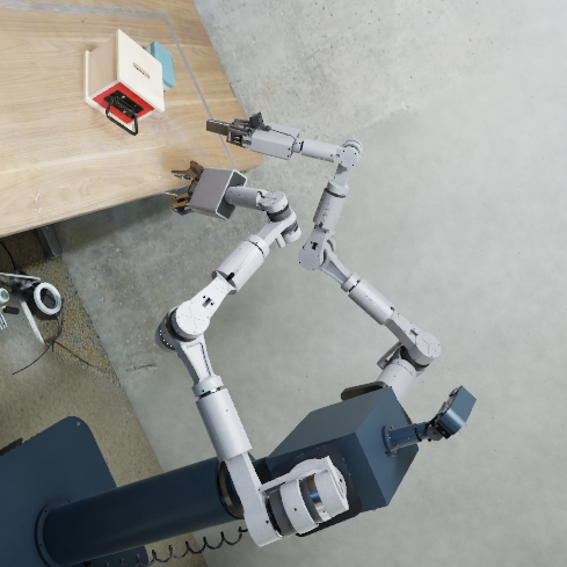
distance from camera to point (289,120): 2.46 meters
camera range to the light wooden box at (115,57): 1.79 meters
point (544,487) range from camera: 2.44 meters
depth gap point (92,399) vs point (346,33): 0.43 meters
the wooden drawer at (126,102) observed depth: 1.83 meters
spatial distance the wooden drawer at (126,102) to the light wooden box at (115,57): 0.10 meters
